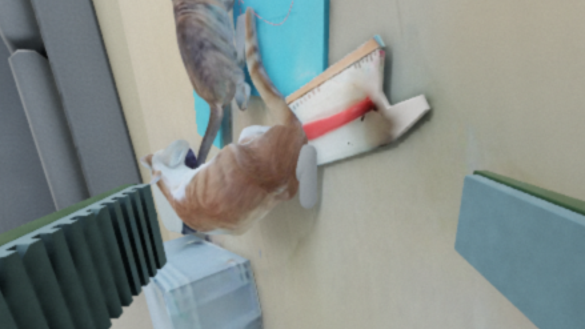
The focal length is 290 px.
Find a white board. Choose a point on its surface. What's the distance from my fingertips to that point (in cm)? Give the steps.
Where the fingertips would meet: pixel (307, 219), depth ≈ 8.1 cm
White board: pixel (360, 112), depth ≈ 31.9 cm
Ahead = object depth - fingertip depth = 31.9 - 8.1 = 23.8 cm
Right of the fingertips ≈ 5.9 cm
Down from the fingertips ≈ -10.7 cm
Distance = √(ahead² + right² + down²) = √(23.8² + 5.9² + (-10.7)²) = 26.8 cm
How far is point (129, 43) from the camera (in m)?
1.188
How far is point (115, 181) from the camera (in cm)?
169.7
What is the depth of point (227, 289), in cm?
68.9
